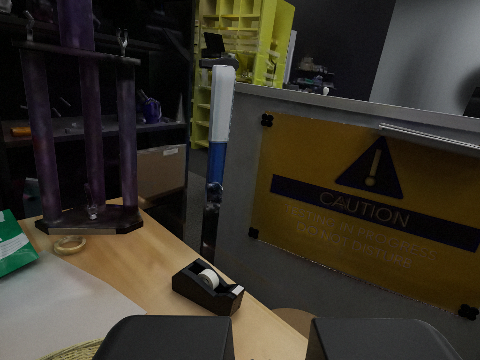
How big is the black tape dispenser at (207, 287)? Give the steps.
True size ≈ 13.6 cm
Edges: (180, 270), (239, 308)
Size in the image = √((239 − 180)² + (308 − 270)²) = 70 px
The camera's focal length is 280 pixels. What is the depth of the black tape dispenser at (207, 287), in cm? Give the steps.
Distance = focal length × true size ÷ size in the image = 280 × 13.6 ÷ 70 = 54.4 cm
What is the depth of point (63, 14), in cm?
57.8
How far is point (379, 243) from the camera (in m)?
1.083
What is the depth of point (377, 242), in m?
1.086
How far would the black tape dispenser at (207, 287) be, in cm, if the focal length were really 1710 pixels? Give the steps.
Distance = focal length × true size ÷ size in the image = 1710 × 13.6 ÷ 70 = 332.2 cm
